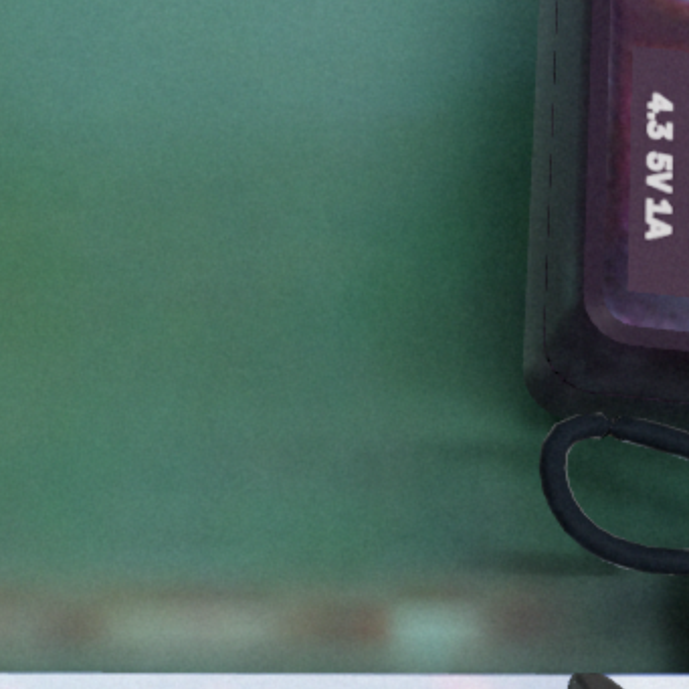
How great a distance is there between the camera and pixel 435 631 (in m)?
0.186

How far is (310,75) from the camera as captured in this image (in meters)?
0.213

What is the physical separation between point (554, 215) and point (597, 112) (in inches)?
0.62

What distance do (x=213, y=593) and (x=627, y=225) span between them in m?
0.074

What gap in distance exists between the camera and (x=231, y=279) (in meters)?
0.201

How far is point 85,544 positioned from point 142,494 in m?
0.011

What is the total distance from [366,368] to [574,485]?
3.4 cm

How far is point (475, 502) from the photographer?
193mm

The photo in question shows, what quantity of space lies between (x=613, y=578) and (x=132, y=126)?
3.85 inches

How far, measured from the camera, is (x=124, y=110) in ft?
0.683

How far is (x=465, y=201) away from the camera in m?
0.208

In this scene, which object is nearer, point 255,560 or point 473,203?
point 255,560

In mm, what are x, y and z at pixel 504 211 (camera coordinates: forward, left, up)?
(208, -24, 20)

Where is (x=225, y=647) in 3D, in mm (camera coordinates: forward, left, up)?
(183, 16, -41)

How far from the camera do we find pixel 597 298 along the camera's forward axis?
0.540ft

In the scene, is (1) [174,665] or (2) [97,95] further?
(2) [97,95]

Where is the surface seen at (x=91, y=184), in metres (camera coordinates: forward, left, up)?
(0.204, 0.038, 0.024)

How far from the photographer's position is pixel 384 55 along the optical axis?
21.6 centimetres

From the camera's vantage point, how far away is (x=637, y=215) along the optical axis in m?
0.168

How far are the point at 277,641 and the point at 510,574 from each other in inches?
1.33

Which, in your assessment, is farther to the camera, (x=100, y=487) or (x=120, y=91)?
(x=120, y=91)
